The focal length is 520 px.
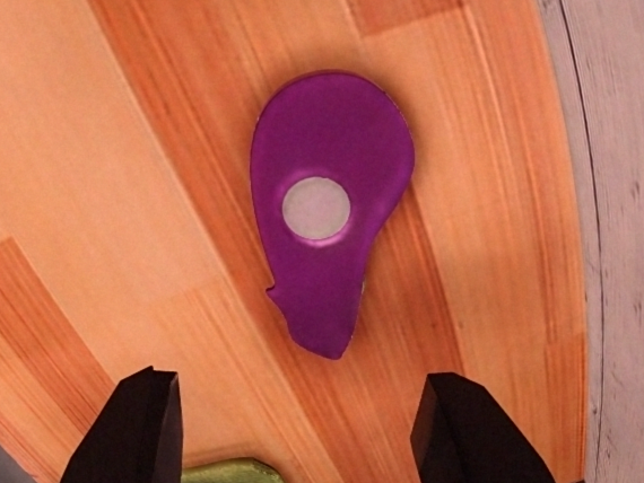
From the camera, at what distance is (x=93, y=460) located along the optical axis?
0.073 m

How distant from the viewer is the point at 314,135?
0.421ft

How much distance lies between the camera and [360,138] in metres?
0.129

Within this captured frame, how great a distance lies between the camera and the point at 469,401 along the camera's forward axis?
0.310 ft

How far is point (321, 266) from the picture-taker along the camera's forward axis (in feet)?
0.476

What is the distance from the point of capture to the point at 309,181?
133 mm

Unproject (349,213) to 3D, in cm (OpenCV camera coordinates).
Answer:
(0.7, -0.7, 13.8)

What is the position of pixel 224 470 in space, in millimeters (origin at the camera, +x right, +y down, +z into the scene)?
(-38, 90, 187)

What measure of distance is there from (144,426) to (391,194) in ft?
0.281

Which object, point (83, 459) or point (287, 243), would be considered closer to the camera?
point (83, 459)

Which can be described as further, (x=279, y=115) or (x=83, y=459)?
(x=279, y=115)

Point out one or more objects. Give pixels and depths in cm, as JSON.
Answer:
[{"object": "purple toy eggplant", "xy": [318, 219], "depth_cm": 13.8}]

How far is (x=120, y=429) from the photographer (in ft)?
0.266

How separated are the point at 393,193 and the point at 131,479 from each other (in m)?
0.095

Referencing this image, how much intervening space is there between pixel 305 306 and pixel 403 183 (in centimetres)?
4.6

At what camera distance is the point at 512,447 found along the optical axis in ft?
0.269
